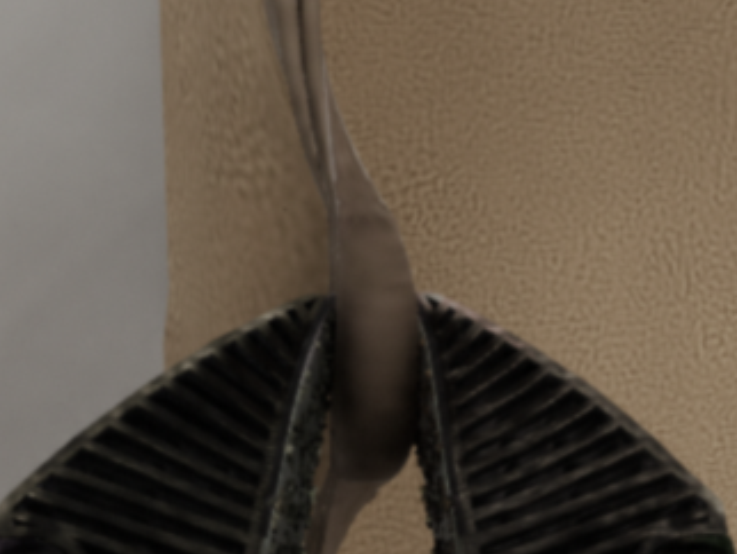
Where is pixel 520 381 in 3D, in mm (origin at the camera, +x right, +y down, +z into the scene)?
(17, 12, 137)

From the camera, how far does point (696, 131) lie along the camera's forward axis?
34.0cm

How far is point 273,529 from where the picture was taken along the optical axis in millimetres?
118

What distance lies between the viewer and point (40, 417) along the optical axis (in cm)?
32.0

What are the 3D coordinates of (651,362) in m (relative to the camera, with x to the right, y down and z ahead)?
(0.082, 0.025, 0.349)

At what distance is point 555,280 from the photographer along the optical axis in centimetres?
33.8

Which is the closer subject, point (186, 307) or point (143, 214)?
point (186, 307)

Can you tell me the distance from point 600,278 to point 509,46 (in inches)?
2.78

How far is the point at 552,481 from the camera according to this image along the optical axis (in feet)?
0.402

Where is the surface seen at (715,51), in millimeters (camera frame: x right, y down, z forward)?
(98, -63, 336)

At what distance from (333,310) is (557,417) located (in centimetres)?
3.2

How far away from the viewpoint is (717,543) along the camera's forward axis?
0.376 ft

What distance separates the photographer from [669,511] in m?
0.121

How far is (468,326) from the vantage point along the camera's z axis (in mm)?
148

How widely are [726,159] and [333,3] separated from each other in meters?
0.122

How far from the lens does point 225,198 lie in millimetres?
194

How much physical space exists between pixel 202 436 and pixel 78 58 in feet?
0.660

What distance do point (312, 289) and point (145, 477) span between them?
0.058m
